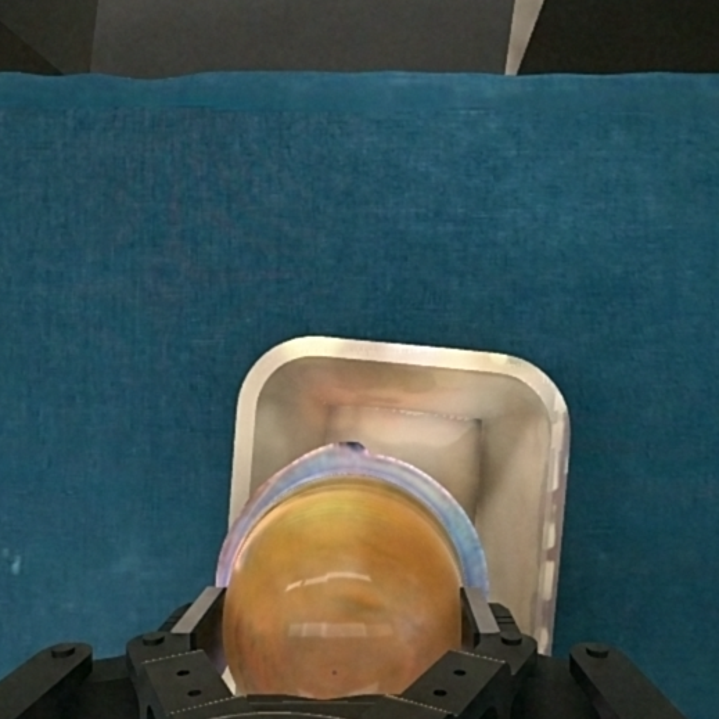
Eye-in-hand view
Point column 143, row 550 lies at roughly three hundred eight millimetres from the camera.
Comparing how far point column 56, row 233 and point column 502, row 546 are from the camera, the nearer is point column 502, row 546.
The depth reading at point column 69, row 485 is three hundred ten millimetres.
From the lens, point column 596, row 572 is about two hundred ninety-two millimetres away.
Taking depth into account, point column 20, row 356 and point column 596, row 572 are two hundred eighty-one millimetres apart.
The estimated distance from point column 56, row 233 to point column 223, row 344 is ninety-two millimetres.
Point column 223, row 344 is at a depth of three hundred five millimetres.
